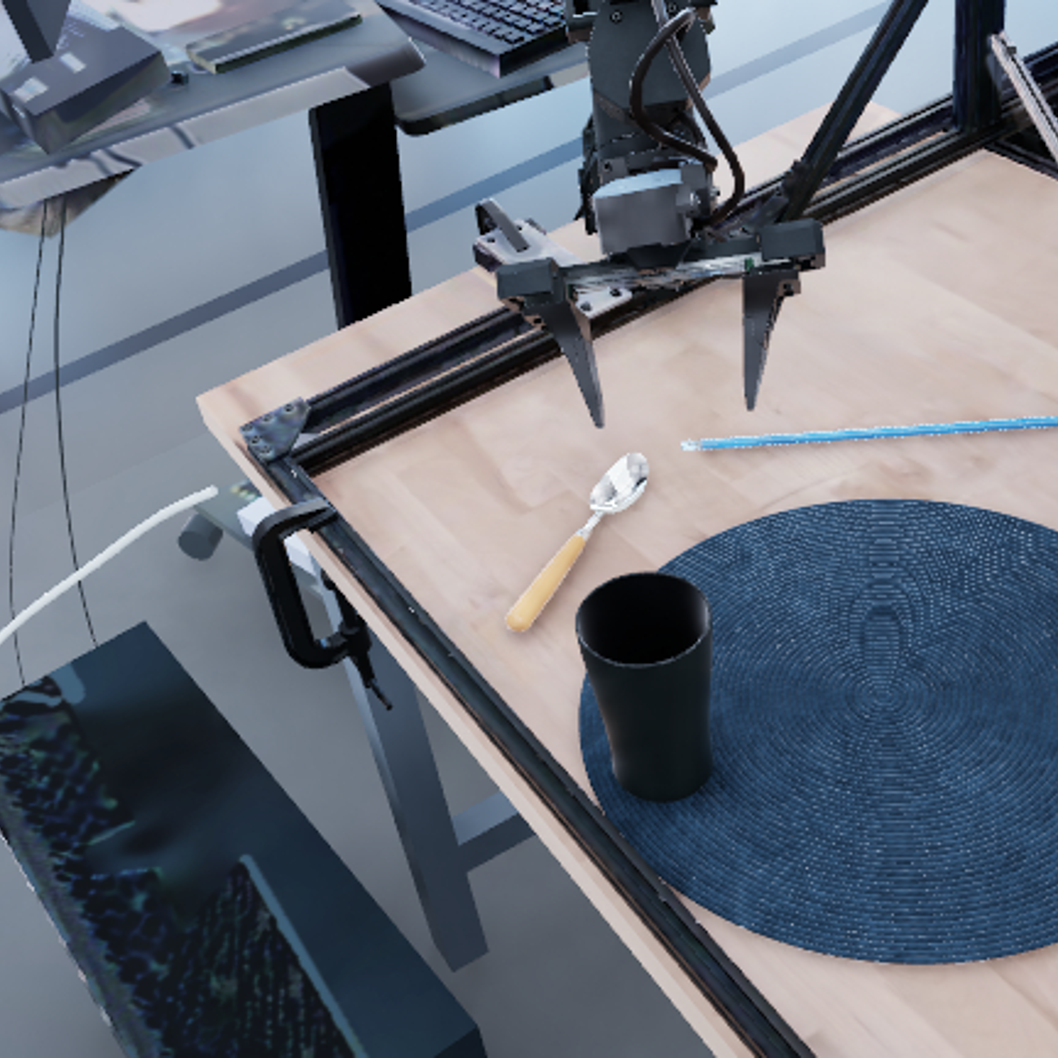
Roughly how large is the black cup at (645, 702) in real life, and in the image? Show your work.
Physical size ≈ 14.1 cm
Endpoints: (643, 571), (647, 800)
Size in pixels = √((647 - 643)² + (800 - 571)²) = 229 px
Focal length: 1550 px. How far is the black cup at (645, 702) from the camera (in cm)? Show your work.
Depth = focal length · physical size / size in pixels = 1550 · 14.1 / 229 = 95.4 cm
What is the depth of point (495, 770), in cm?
100.3
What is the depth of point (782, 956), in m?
0.85
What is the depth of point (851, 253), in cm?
134.7
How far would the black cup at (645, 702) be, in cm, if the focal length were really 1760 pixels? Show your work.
Depth = focal length · physical size / size in pixels = 1760 · 14.1 / 229 = 108.4 cm
